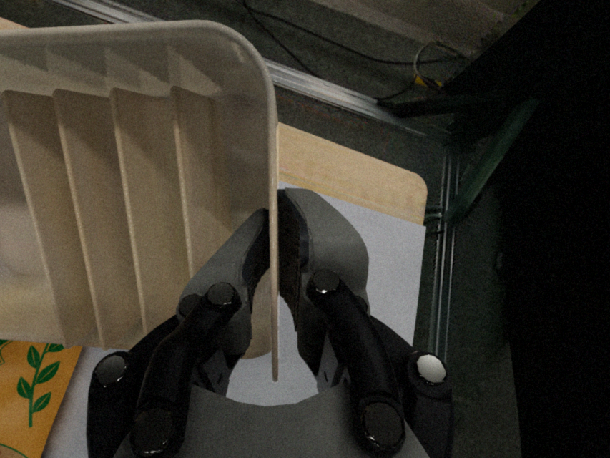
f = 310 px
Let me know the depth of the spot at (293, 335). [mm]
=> Close to 337 millimeters.
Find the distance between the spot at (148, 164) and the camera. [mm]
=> The spot at (148, 164) sits about 139 millimeters away.
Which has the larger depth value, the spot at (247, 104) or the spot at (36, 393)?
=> I think the spot at (36, 393).
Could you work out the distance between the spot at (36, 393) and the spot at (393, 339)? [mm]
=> Roughly 317 millimeters.
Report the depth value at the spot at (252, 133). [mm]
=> About 176 millimeters.
